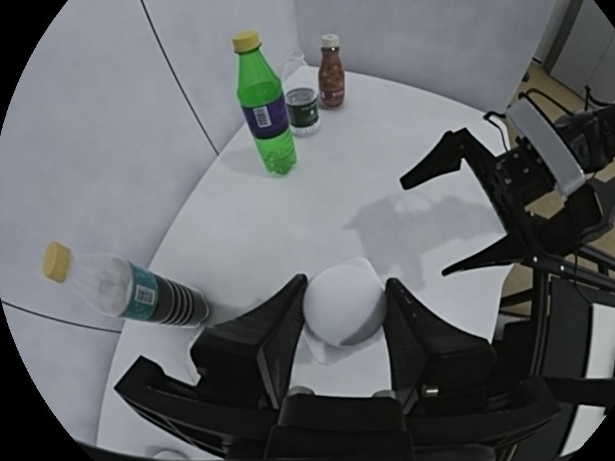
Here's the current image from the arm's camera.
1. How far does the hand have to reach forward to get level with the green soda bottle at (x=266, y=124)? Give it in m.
about 0.198 m
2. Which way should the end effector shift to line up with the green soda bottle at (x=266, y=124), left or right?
left
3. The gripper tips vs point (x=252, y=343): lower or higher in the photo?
higher
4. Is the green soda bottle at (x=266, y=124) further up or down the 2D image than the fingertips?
up
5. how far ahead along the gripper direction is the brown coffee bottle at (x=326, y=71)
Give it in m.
about 0.354 m
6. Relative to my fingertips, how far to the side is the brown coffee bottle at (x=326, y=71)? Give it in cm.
left by 4.2 cm
